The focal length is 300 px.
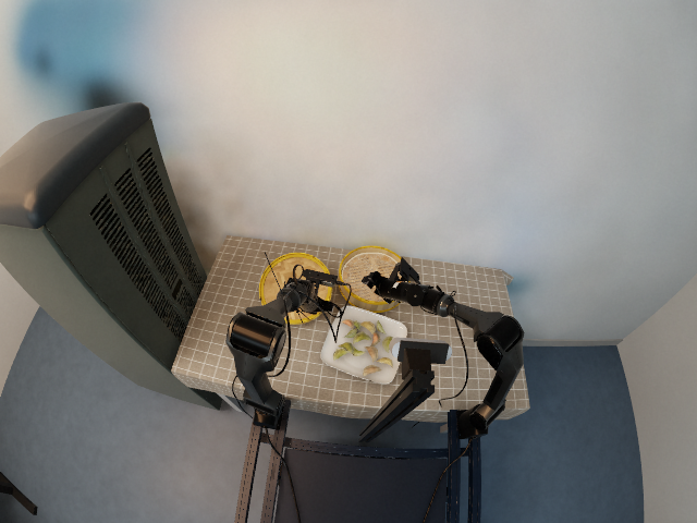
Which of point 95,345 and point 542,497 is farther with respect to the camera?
point 542,497

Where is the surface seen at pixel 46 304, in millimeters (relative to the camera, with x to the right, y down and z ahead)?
(-1051, 150, 670)

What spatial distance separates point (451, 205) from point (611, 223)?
790mm

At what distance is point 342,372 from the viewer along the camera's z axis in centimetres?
92.5

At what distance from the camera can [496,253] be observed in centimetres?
119.8

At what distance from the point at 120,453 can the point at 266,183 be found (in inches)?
67.80

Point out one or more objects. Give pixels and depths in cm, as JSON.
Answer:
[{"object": "white rectangular plate", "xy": [345, 363], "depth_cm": 93.6}]

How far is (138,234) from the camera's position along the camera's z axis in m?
0.694

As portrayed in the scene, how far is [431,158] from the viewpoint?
2.969 feet

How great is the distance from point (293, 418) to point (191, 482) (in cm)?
69.5

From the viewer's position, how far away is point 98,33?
55.0 centimetres

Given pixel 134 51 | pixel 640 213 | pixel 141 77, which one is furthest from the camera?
pixel 640 213

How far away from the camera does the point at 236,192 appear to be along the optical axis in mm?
1079

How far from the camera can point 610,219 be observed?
3.140 ft

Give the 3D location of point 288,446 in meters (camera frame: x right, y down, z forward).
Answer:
(-0.179, 0.545, 0.769)

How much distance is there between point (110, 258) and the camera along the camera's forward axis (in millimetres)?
581

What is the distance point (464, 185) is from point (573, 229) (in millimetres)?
574

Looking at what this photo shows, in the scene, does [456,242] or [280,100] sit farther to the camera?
[456,242]
